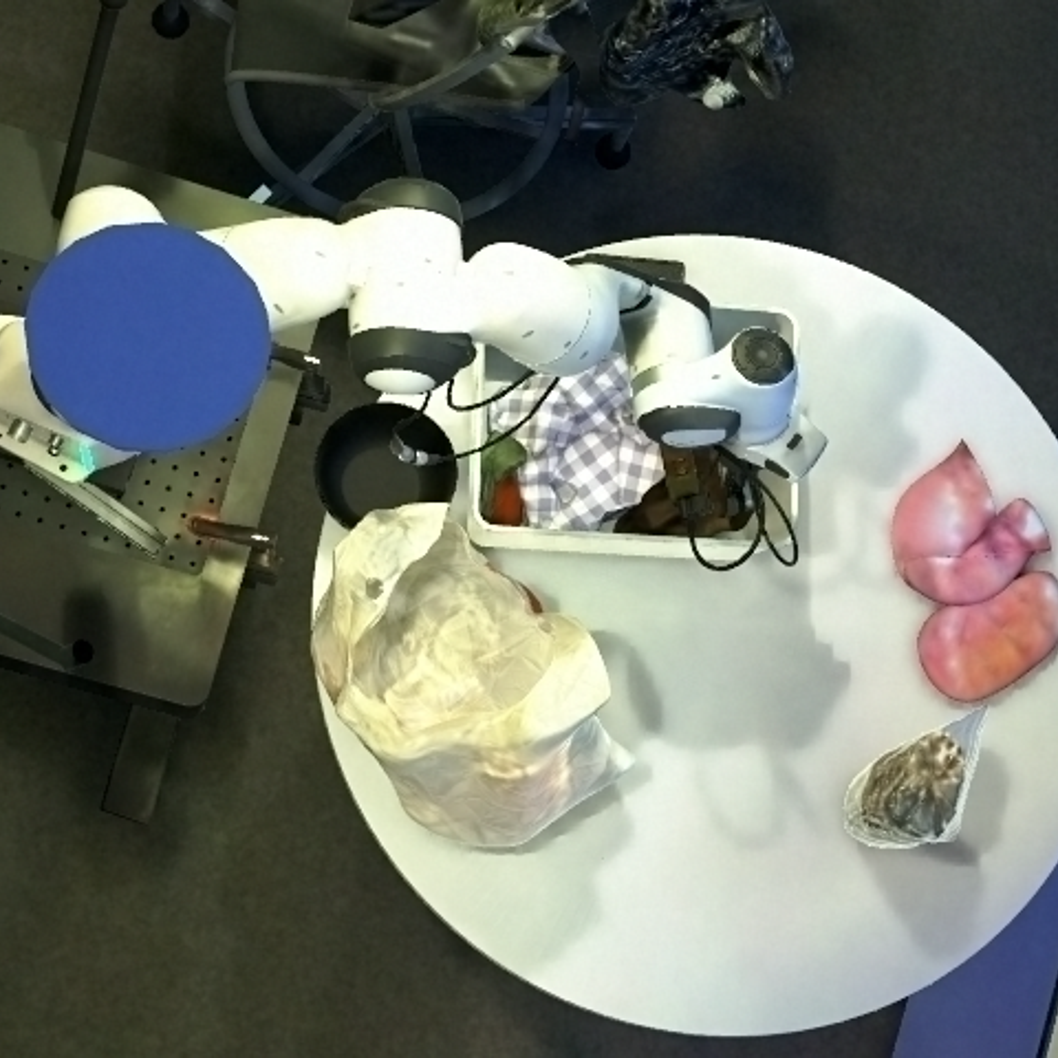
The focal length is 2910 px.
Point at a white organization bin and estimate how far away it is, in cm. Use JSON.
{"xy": [519, 536], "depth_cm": 337.9}
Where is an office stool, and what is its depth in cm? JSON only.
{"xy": [499, 87], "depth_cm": 371.6}
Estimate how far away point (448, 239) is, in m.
2.860
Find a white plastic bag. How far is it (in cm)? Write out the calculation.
Location: (530, 748)
Endpoints: (358, 524), (561, 813)
Size in the image = √((561 - 358)² + (813 - 524)²) = 353 px
Actual size ≈ 40.5 cm
Depth = focal length × actual size / size in the image = 2910 × 40.5 / 353 = 333.9 cm
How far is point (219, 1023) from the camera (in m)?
3.976
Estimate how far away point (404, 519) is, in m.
3.212
